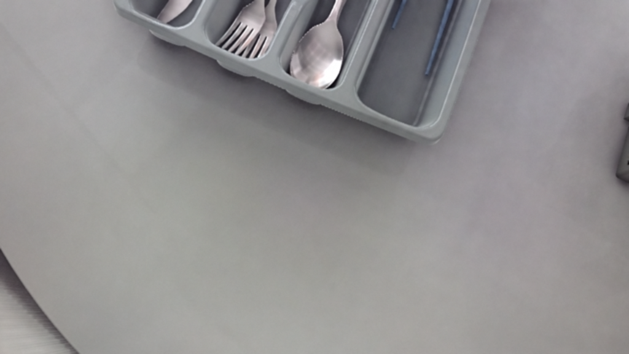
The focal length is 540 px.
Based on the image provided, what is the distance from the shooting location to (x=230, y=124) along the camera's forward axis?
471 millimetres

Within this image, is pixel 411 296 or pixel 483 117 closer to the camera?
pixel 411 296

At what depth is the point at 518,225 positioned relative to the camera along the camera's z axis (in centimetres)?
48.2

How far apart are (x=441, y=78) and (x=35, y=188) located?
0.35 meters

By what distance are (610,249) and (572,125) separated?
0.392 feet

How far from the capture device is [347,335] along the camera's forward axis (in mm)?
439

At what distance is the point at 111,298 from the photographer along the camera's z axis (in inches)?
16.67

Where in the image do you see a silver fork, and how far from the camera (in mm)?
(249,16), 485 mm

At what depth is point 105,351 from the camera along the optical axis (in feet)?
1.36

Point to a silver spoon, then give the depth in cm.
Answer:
[326, 54], 48.5 cm

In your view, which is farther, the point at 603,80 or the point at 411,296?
the point at 603,80

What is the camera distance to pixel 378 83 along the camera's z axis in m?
0.49

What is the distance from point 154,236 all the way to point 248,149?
107mm

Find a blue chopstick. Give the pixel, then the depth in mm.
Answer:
(438, 39), 508 mm

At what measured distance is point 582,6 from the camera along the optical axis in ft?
1.80

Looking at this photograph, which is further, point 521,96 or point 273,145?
point 521,96

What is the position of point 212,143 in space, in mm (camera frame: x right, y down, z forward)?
(-87, -29, 465)

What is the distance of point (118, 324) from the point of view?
41.9 cm

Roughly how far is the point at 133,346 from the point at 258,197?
15.2 centimetres

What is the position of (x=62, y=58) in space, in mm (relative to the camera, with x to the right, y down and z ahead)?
(-217, -103, 467)
